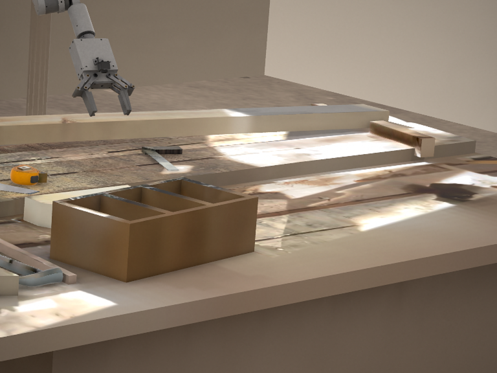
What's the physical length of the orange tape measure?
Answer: 0.08 m
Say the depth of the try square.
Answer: 4.83 m
